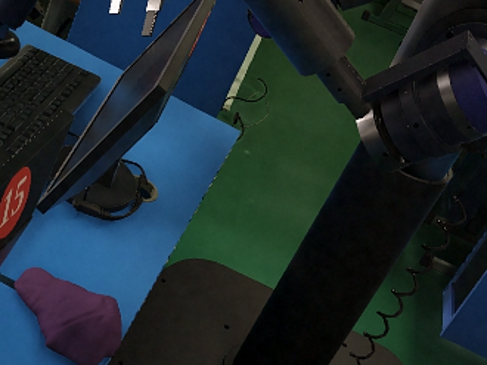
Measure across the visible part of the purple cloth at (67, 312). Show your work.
Physical size ~ 9.9 cm
Opposite edges: (52, 350), (79, 285)
Size in the image = sqrt((79 - 52)**2 + (350 - 285)**2) = 70 px
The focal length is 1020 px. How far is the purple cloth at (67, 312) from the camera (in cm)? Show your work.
Distance from the camera = focal length * physical size / size in the image = 1020 * 9.9 / 70 = 144.3 cm
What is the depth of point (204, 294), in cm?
214.6
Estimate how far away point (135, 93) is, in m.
1.495
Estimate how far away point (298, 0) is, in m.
1.116
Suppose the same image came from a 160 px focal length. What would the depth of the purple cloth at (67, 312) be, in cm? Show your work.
Distance from the camera = focal length * physical size / size in the image = 160 * 9.9 / 70 = 22.6 cm
